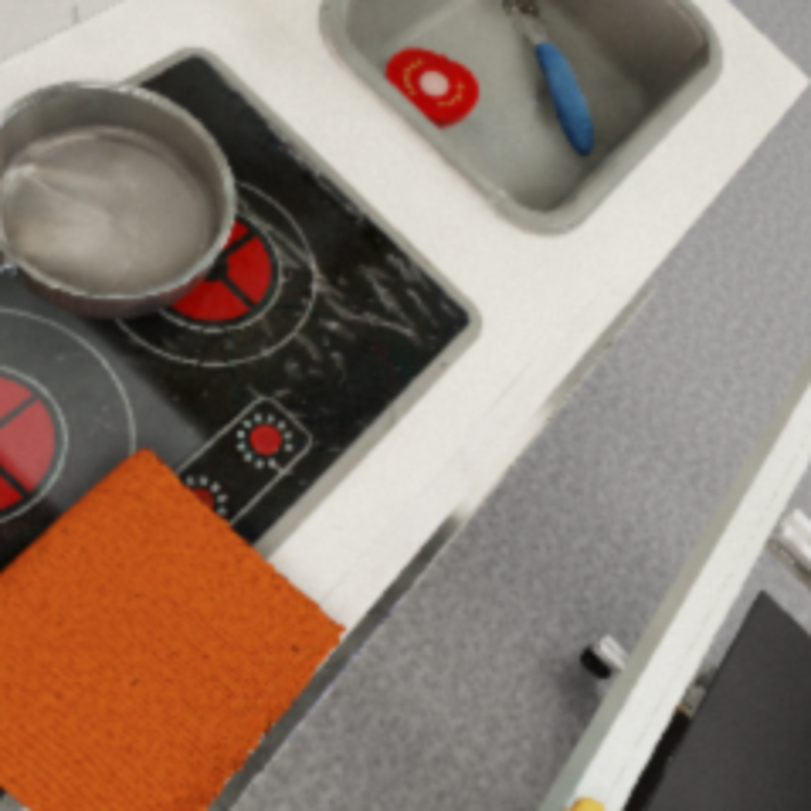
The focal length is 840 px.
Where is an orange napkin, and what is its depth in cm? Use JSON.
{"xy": [205, 649], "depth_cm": 29.5}
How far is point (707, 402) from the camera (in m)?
1.271
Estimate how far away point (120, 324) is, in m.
0.336
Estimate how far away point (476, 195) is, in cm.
42.9
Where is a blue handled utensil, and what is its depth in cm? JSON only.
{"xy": [564, 79], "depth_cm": 55.5}
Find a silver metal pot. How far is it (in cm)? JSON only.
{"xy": [93, 208], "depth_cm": 34.9}
